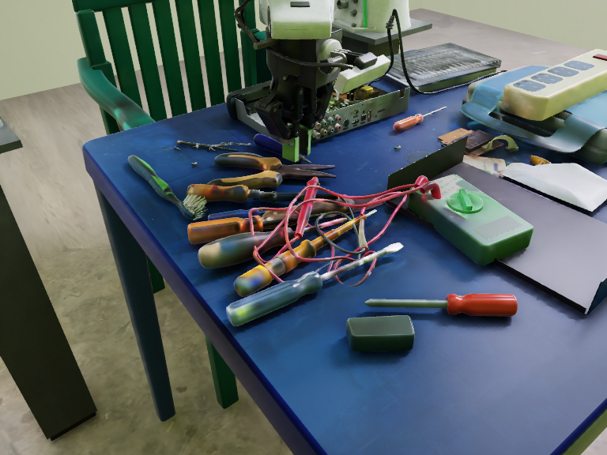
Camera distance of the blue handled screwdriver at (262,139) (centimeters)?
73.5 cm
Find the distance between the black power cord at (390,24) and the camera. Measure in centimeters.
79.6 cm
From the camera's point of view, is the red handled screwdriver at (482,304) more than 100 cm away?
Nope
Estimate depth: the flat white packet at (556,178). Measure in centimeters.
63.0 cm
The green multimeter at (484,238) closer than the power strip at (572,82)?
Yep
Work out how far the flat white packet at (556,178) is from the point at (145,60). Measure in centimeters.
94.7 cm
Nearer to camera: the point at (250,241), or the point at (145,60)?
The point at (250,241)
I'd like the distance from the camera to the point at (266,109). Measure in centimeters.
61.0 cm
